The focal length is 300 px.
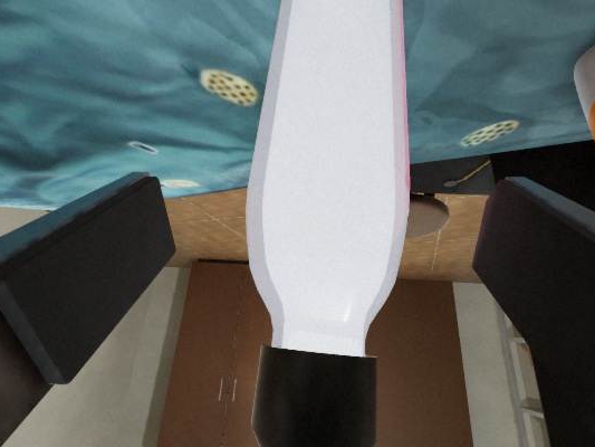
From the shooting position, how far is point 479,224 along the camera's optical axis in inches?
59.99

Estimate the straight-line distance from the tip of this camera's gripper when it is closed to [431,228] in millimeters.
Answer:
875

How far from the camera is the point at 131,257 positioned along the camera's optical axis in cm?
6.5

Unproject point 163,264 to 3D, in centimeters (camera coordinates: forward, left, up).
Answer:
(7.8, 3.5, -1.1)

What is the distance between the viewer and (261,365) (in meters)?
0.075

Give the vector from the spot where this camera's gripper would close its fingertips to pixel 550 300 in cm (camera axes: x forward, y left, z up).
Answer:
(-2.6, -3.8, -1.4)

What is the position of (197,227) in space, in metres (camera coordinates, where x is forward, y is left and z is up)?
(1.844, 0.623, -0.023)

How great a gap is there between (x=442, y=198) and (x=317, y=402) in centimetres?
138.8

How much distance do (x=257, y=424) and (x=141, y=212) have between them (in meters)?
0.056

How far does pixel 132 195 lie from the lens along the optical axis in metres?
0.065

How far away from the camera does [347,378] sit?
0.067m

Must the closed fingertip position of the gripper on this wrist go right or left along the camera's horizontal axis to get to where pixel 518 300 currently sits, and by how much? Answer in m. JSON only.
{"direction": "right", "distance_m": 0.039}

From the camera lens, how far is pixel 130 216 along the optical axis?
0.064 m

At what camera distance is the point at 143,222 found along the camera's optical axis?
0.226 ft

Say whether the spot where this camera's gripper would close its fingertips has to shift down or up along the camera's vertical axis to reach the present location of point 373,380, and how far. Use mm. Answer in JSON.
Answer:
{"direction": "down", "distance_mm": 39}

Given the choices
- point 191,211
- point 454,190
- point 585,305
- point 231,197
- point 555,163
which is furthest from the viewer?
point 191,211

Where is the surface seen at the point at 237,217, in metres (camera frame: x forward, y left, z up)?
(1.648, 0.334, 0.035)

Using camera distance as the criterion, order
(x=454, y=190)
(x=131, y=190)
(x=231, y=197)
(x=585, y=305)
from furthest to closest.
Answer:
1. (x=231, y=197)
2. (x=454, y=190)
3. (x=131, y=190)
4. (x=585, y=305)

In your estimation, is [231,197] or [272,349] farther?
[231,197]

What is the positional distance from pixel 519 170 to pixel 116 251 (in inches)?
17.50

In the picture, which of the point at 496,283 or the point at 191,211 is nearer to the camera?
the point at 496,283

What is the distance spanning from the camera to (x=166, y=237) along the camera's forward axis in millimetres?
79

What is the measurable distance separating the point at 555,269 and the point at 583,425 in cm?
35.5

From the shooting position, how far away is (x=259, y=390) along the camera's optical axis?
73mm

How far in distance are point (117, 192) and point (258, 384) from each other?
56mm

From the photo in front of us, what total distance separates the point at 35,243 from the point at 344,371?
6.3 centimetres
